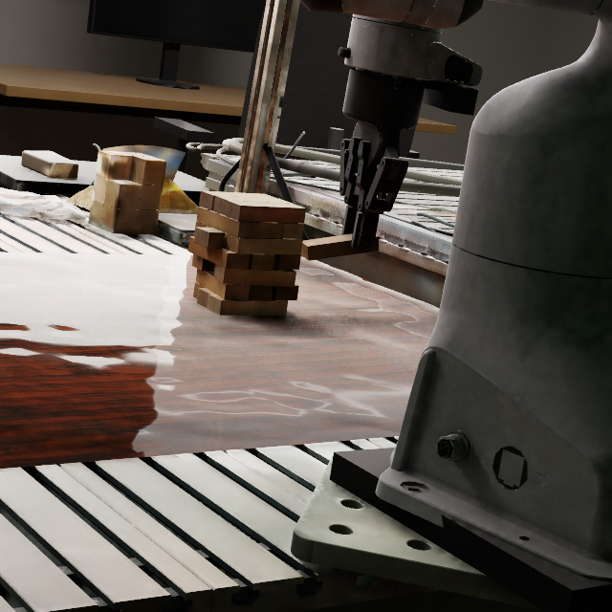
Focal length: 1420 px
Find the depth of the white cloth at pixel (x=30, y=207). Report lengths in m. No need to be exact. Tell me briefly.
Answer: It's about 1.7 metres away.
What's the range from the camera to the rectangular box at pixel (x=60, y=165), in m? No need to be exact. Tell me briefly.
Answer: Roughly 1.9 metres.
In three-dimensional space, how far apart are the rectangular box at pixel (x=60, y=165) and the white cloth at pixel (x=30, y=207), in m? No need to be exact. Tell me briefly.
Answer: Approximately 0.2 metres.
which is deeper the block puzzle at pixel (x=119, y=203) or pixel (x=267, y=385)
Tell me briefly.
Answer: The block puzzle at pixel (x=119, y=203) is more distant.
Compared with pixel (x=405, y=108), is pixel (x=22, y=201) farther from the camera? Write 1 for yes and 0 for no.
Answer: 1
I'd like to know which is nearer the camera: pixel (x=536, y=546) or pixel (x=49, y=269). Tell me briefly.
Answer: Pixel (x=536, y=546) is in front.
what is distance of pixel (x=586, y=218) to the camera
Report lengths in m. No need to be exact. Tell me briefly.
Answer: The camera is 0.8 metres from pixel (x=586, y=218).
